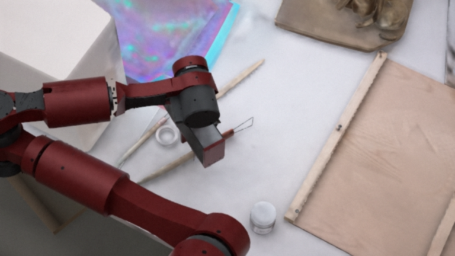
Input: is the white tape roll thinner than 0.06 ft across
Format: JSON
Output: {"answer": false}
Input: Work out how far the white tape roll near 163,127 is from the small jar near 265,232. Report lengths in feet. Format: JSON
Output: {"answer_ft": 1.0}
